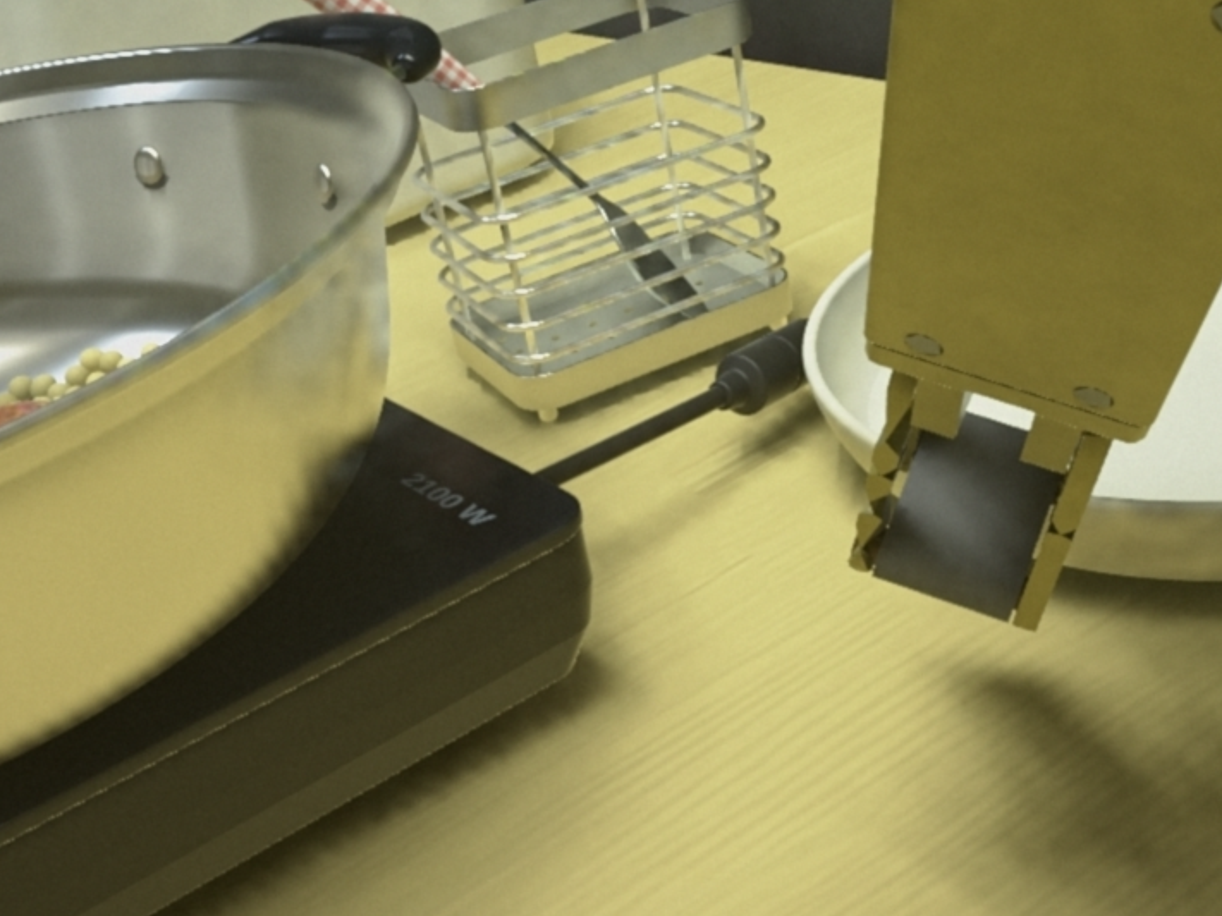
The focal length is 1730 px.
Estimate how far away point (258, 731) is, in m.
0.337
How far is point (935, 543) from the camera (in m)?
0.286
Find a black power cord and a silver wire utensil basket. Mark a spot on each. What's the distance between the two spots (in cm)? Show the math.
Black power cord: pixel (750, 377), depth ≈ 46.2 cm
Silver wire utensil basket: pixel (525, 315), depth ≈ 50.5 cm
Gap across the image ≈ 6.6 cm
Depth gap = 50.5 - 46.2 = 4.3 cm
Straight-line distance = √(gap across the image² + depth gap²) = √(6.6² + 4.3²) = 7.9 cm
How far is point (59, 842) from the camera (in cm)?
32.0
